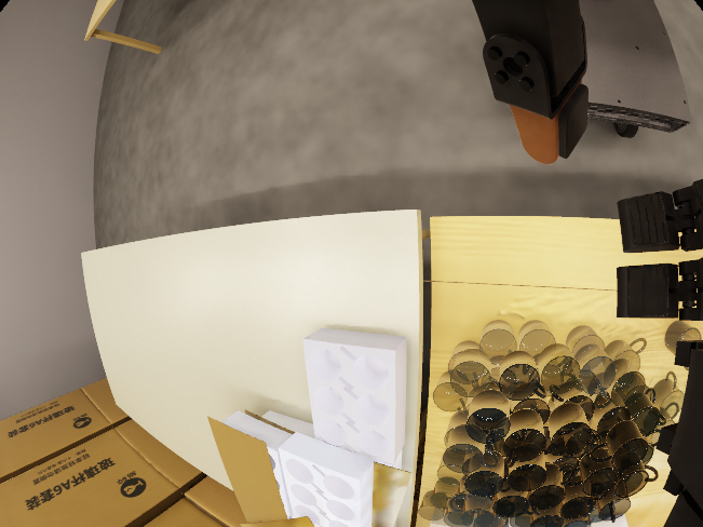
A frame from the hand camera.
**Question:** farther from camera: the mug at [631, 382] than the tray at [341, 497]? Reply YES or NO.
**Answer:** NO

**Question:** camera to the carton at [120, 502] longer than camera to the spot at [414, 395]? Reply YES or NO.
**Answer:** YES

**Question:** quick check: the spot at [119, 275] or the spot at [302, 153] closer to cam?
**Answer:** the spot at [119, 275]

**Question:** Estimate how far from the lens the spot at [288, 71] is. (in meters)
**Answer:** 1.355 m

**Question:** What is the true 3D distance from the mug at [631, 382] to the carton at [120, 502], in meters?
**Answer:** 1.447 m

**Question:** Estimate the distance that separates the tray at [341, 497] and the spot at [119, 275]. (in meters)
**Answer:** 1.002 m

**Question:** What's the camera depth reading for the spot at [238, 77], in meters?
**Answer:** 1.505 m

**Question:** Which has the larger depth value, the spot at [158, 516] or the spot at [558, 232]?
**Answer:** the spot at [158, 516]

